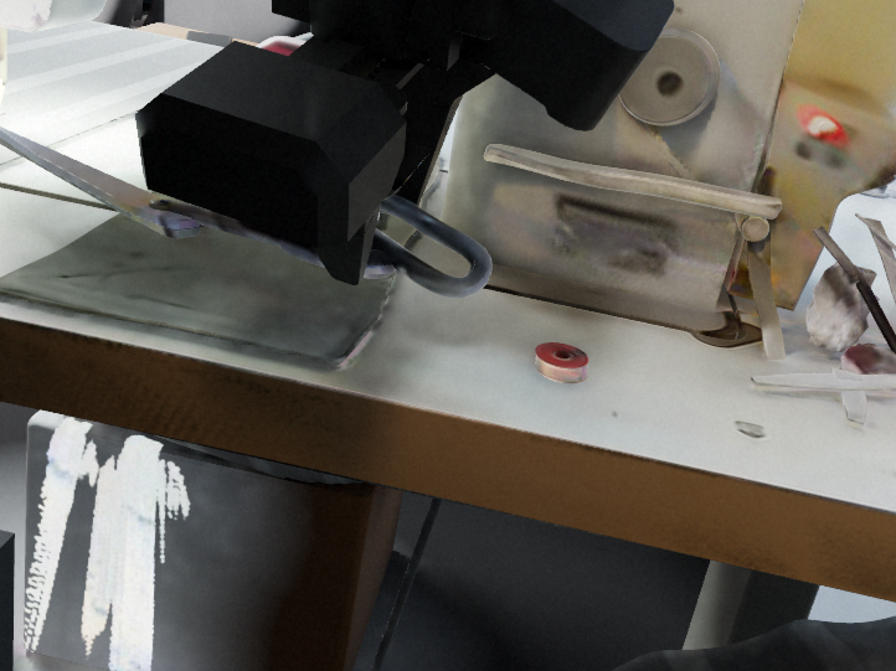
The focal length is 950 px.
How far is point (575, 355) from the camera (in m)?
0.360
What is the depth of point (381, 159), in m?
0.247
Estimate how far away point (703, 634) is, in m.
0.688
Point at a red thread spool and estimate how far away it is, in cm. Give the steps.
Location: (571, 359)
Edges: (534, 362), (588, 362)
Apparent span = 588 − 534 = 54 px
Actual span ≈ 2.0 cm
Distance = focal length × actual span / apparent span = 950 × 2.0 / 54 = 35.2 cm
